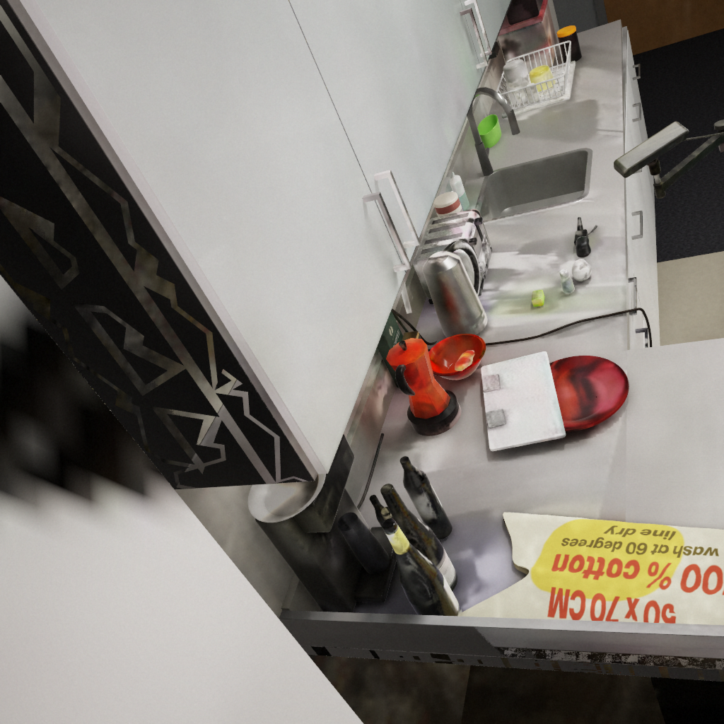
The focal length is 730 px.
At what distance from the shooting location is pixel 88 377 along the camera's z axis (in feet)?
3.507

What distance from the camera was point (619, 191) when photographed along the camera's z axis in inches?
92.14

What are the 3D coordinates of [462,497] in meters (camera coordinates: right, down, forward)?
(0.222, 0.300, 1.613)

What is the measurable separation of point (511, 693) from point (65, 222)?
1926 mm

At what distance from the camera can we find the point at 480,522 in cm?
153.9

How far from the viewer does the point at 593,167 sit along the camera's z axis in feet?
8.309

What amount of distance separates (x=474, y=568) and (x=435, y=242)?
42.40 inches

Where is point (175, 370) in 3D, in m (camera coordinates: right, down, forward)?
(-0.321, 0.015, 1.252)

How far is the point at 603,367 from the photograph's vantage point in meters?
1.726

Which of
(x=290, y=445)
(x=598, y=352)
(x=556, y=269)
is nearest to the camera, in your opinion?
(x=290, y=445)

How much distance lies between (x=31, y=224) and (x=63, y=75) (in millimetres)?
330

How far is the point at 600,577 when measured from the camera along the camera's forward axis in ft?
4.286

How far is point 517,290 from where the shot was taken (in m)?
2.143

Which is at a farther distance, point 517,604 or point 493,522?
point 493,522

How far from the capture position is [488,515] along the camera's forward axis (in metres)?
1.545

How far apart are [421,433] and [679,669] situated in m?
0.809

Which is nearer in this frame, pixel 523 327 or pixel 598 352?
pixel 598 352
